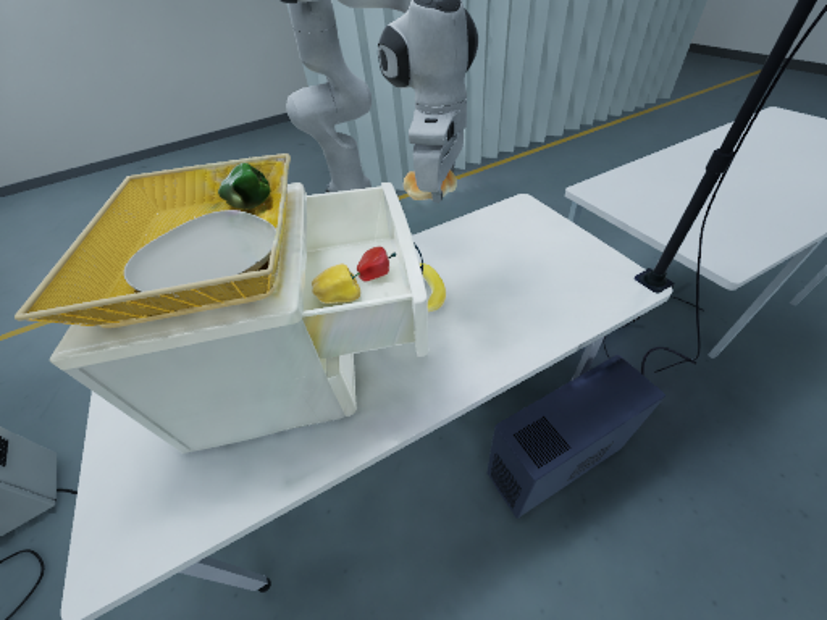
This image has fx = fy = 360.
Would you say the yellow bell pepper located at (340, 291) is wider than 8 inches? Yes or no?
=> no
Distance from camera: which is greater, the computer or the red bell pepper located at (377, 267)?
=> the computer
